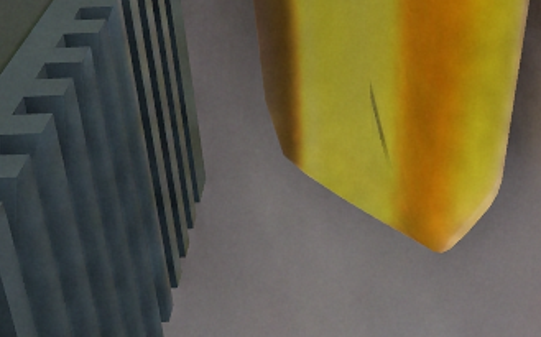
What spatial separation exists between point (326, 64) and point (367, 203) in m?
0.014

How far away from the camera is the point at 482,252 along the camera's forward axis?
0.121 metres

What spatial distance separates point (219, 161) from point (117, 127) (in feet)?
0.262

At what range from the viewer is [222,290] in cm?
15.6

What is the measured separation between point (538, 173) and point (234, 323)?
2.45 inches

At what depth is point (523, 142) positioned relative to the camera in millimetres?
111

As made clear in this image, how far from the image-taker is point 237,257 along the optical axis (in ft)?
0.492

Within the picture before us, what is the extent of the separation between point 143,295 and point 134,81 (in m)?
0.014

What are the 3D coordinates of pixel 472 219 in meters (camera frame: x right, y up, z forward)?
(0.020, -0.005, 0.103)

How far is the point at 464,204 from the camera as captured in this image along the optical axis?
99 millimetres

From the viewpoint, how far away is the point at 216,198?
0.147 metres

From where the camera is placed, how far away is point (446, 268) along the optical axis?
12.6 centimetres

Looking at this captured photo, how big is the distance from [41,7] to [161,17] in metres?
0.014

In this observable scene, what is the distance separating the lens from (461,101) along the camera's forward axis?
0.294 ft

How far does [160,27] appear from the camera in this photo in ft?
0.251

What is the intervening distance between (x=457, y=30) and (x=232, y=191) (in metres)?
0.064

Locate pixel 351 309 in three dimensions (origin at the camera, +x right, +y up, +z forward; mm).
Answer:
(11, -19, 140)

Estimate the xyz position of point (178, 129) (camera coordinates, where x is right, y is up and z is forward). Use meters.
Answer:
(-0.007, 0.003, 0.081)
